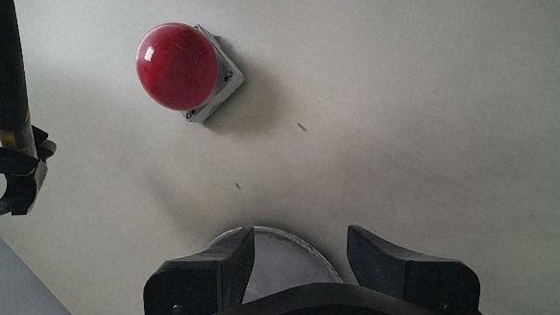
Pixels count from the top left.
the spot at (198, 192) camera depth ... 29.5 cm
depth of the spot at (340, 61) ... 22.6 cm
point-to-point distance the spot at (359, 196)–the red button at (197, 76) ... 20.1 cm
